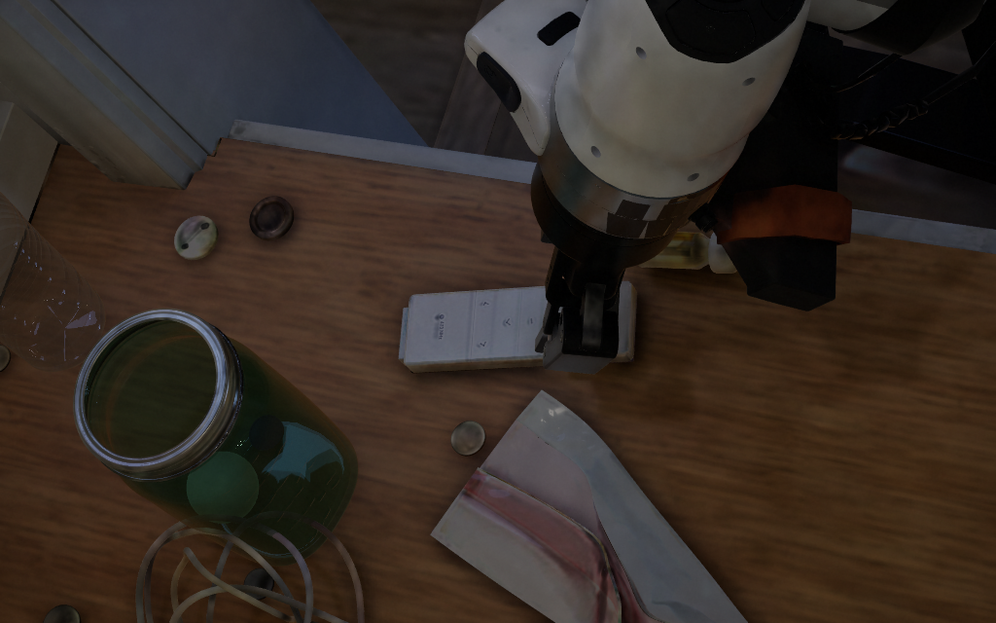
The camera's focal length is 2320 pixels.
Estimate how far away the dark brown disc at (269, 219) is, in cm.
135.3
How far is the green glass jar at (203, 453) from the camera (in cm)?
117.9
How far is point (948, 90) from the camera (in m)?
1.112
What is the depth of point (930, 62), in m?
2.098
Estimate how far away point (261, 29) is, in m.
1.432
